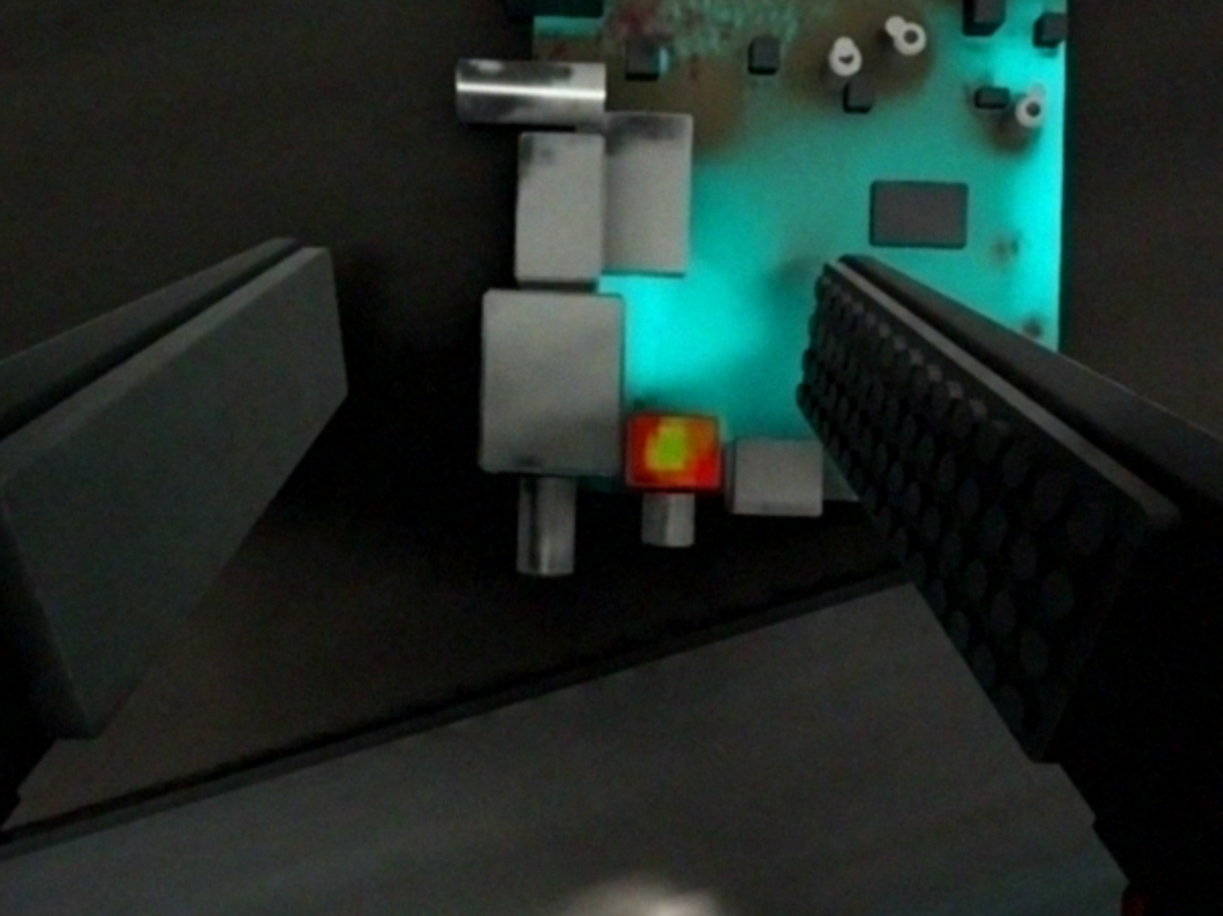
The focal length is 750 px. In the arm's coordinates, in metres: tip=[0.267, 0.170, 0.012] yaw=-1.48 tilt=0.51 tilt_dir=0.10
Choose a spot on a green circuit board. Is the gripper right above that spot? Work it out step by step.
Green circuit board: pixel (710, 51)
Where the gripper would land: (572, 323)
Gap right in the image ≈ 0.021 m
Gap up in the image ≈ 0.048 m
Image right, in the arm's axes = (cos(yaw), sin(yaw)) = (cos(-1.48), sin(-1.48)) = (0.091, -0.996)
Image up, in the arm's axes = (-sin(yaw), cos(yaw)) = (0.996, 0.091)
Move = gap right × image right + gap up × image up = 0.021 × (0.091, -0.996) + 0.048 × (0.996, 0.091) = (0.050, -0.017) m
Target = tip + move = (0.267, 0.170) + (0.050, -0.017) = (0.317, 0.153) m
Distance to move = √(0.050² + (-0.017)²) = 0.053 m
Lined up (within 0.02 m)? 0.053 ≥ 0.02, so no
